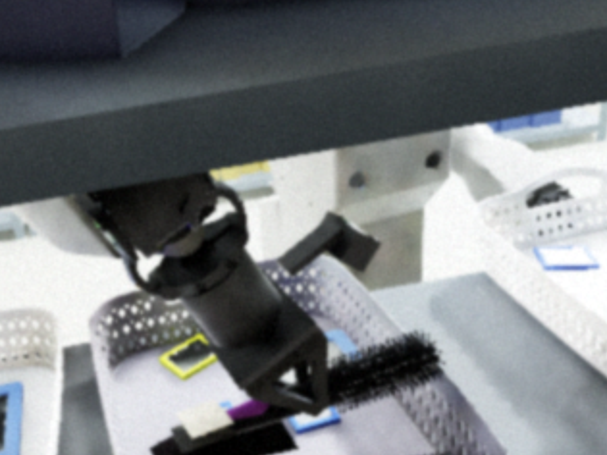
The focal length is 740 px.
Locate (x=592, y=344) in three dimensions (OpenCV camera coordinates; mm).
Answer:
(241, 99, 710)

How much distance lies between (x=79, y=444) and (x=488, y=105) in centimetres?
48.7

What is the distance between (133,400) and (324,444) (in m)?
0.18

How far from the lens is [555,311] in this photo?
2.443 feet

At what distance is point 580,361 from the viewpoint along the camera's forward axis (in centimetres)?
73.8

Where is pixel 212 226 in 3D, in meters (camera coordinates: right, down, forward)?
(-0.064, -0.001, 0.505)

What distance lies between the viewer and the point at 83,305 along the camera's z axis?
2.30 m

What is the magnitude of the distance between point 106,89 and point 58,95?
0.02 meters

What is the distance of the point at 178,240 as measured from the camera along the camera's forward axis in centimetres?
47.0

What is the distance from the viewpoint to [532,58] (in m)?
0.32

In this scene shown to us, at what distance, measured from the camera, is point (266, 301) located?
500 millimetres

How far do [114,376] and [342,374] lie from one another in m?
0.26

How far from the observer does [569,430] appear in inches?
26.12

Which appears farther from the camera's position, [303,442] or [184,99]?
[303,442]

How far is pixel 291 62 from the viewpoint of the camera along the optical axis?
0.31m
